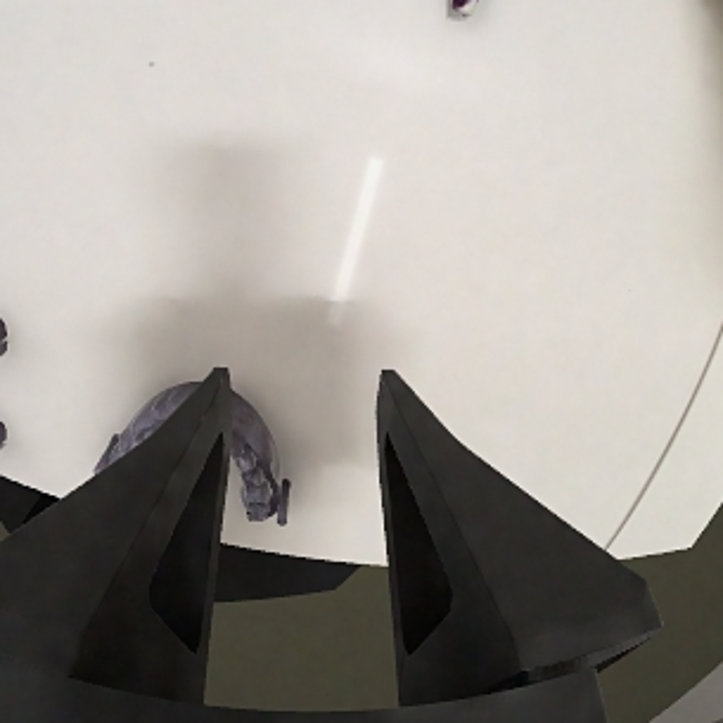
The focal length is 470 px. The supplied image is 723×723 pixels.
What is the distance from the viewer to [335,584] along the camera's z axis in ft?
2.360

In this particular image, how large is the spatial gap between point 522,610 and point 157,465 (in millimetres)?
53

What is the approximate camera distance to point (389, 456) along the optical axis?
0.337 ft

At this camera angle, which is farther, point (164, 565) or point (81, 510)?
point (164, 565)

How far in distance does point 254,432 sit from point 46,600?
0.491 ft

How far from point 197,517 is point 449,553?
0.055m

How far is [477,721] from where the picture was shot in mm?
35

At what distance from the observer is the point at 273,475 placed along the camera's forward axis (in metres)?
0.194

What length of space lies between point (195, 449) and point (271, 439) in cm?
12.5

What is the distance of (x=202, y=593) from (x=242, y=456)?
9.6 centimetres

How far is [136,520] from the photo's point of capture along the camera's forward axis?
0.175ft

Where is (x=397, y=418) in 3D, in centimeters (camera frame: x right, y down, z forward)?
(0.7, 1.1, 9.0)

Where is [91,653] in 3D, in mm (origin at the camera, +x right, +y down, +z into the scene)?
(-26, 32, 37)

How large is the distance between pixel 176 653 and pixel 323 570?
69.4 centimetres

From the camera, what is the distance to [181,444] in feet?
0.236

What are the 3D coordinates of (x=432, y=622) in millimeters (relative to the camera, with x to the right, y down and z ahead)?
(15, 54, 87)

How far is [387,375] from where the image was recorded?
0.104m

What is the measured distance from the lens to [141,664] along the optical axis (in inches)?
1.96

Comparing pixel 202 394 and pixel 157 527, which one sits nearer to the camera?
pixel 157 527

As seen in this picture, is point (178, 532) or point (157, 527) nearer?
point (157, 527)

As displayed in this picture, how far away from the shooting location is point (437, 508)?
0.217 feet
